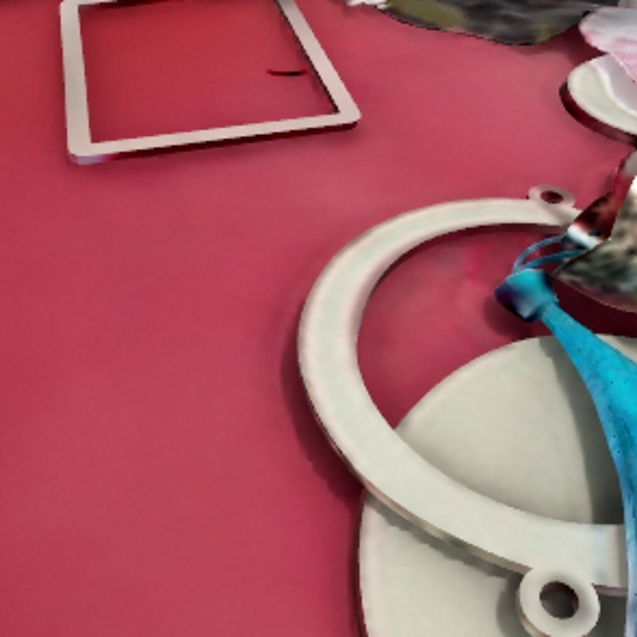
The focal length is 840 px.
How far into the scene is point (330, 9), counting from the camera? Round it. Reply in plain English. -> Somewhere near 9 inches.
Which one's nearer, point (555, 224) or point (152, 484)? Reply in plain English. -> It's point (152, 484).
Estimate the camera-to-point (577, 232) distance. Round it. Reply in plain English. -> Looks like 6 inches.
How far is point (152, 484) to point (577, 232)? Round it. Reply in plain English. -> It comes to 3 inches.
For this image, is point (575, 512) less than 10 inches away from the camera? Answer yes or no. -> yes
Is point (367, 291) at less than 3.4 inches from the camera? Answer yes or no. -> no
